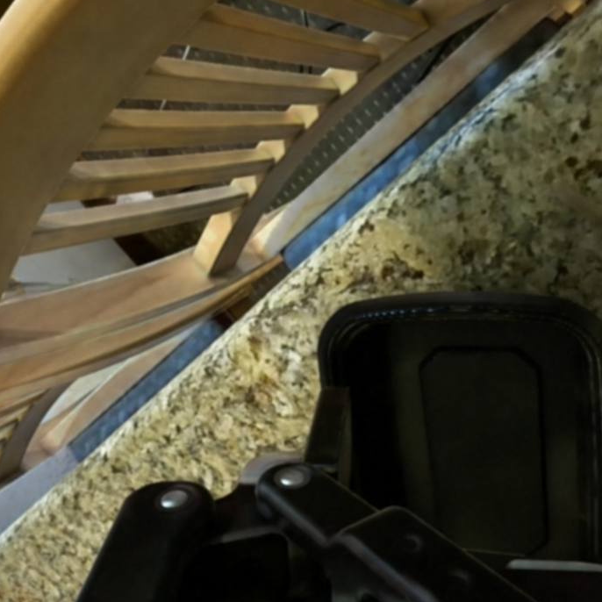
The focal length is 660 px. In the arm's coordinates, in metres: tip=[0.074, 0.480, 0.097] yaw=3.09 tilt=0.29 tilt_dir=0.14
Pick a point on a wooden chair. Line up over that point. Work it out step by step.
Wooden chair: pixel (65, 30)
Going straight down, the gripper lands at: (566, 236)
Gap right in the picture: about -0.222 m
Gap up in the picture: about 0.087 m
Picture right, in the arm's axes = (cos(yaw), sin(yaw)) = (cos(3.09), sin(3.09)) = (-0.999, 0.052)
Picture up, in the arm's axes = (-sin(yaw), cos(yaw)) = (-0.052, -0.999)
Move = gap right * picture right + gap up * picture up = -0.222 * (-0.999, 0.052) + 0.087 * (-0.052, -0.999) = (0.217, -0.098) m
Goal = tip + move = (0.074, 0.480) + (0.217, -0.098) = (0.291, 0.382) m
Distance to move = sqrt(0.217^2 + (-0.098)^2) = 0.238 m
Lined up before the move (within 0.02 m)? 0.238 >= 0.02, so no
